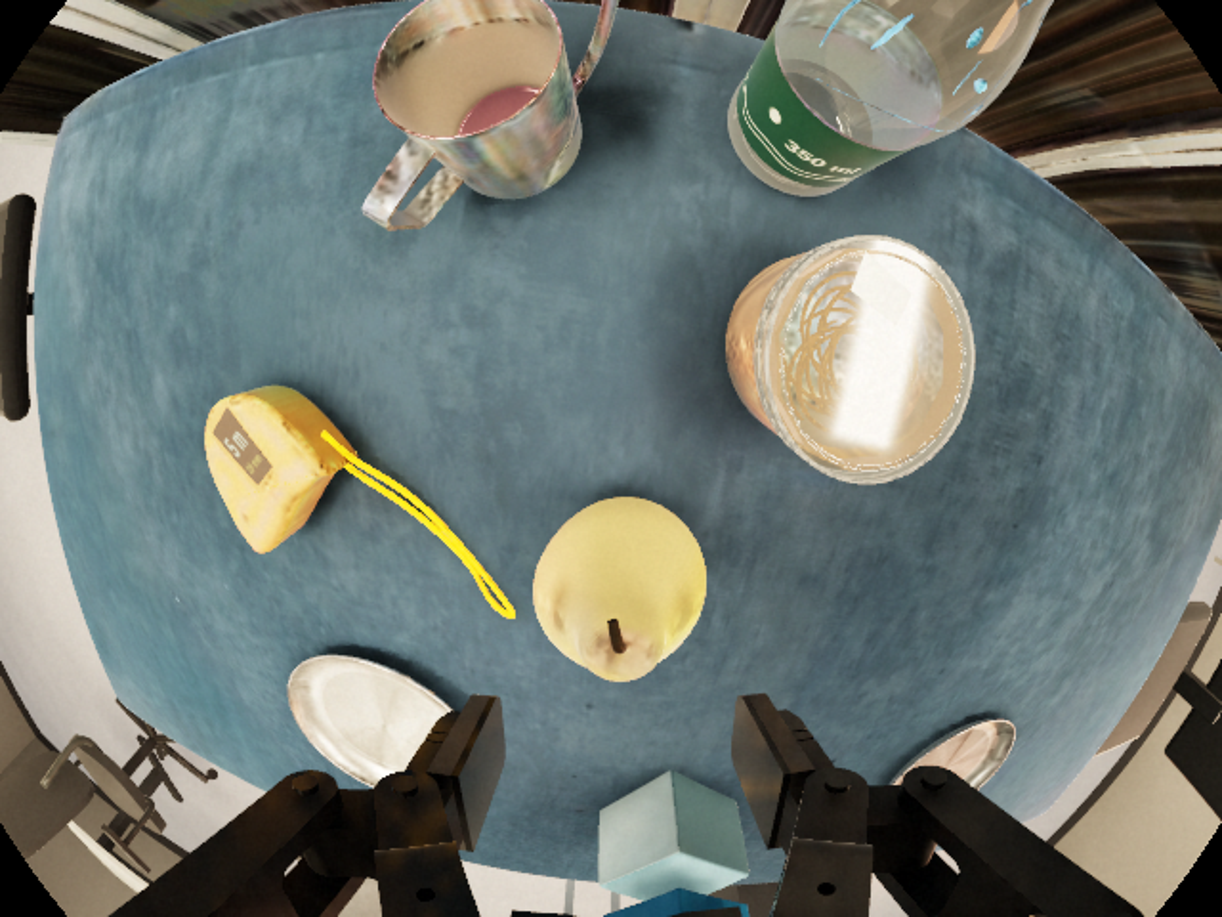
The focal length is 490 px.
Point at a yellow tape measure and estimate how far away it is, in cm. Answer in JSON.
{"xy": [275, 490], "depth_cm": 18.6}
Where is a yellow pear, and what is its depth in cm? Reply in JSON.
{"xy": [606, 595], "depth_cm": 15.0}
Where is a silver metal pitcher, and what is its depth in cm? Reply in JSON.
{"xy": [466, 60], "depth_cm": 13.3}
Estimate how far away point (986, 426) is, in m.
0.20
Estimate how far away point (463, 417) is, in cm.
20.8
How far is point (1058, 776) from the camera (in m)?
0.32
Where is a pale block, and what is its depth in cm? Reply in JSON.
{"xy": [699, 851], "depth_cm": 21.8}
